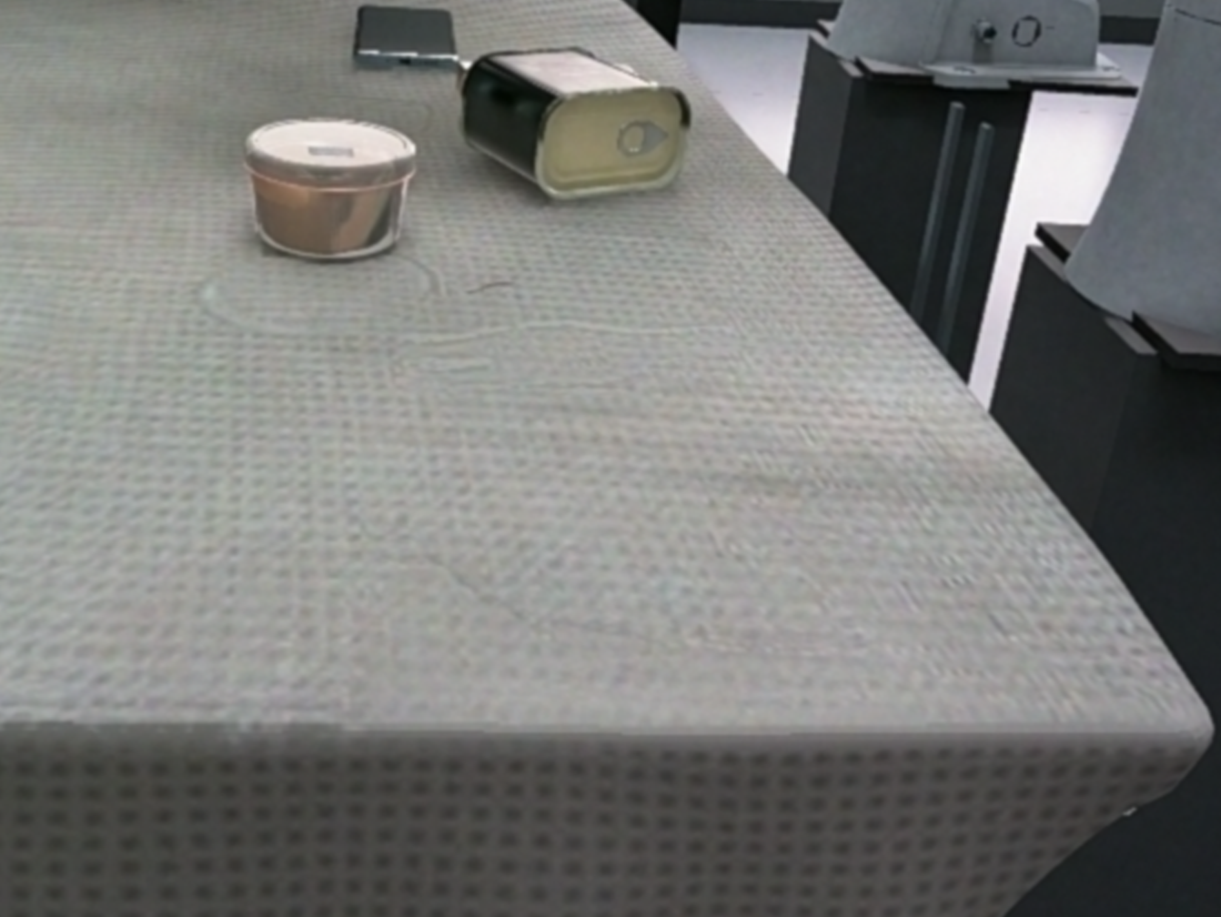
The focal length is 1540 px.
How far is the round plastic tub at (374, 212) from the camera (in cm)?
73.8
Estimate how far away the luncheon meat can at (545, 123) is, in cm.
87.6
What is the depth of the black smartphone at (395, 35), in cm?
113.6
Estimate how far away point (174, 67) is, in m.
1.040
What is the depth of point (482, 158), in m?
0.898
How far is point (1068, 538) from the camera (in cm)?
53.7
